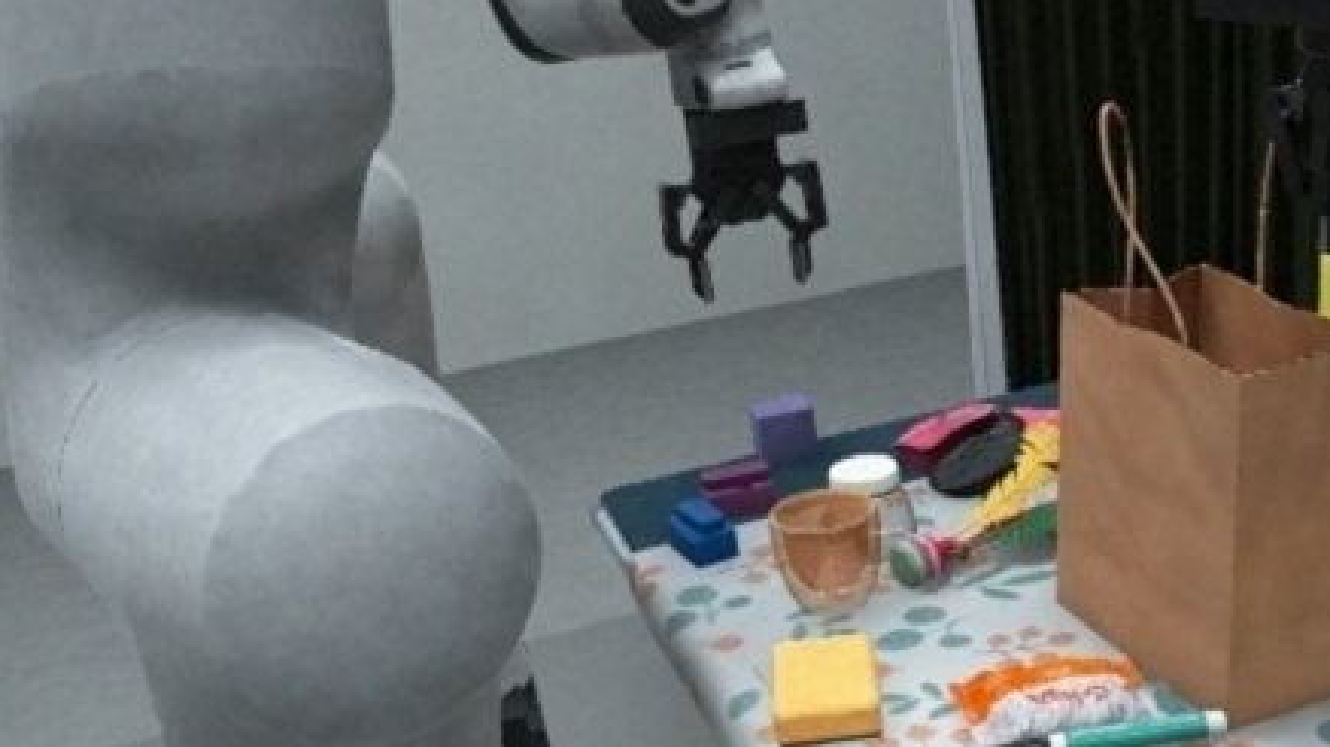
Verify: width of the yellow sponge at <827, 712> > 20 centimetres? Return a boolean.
False
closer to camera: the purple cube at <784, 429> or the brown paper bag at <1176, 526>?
The brown paper bag
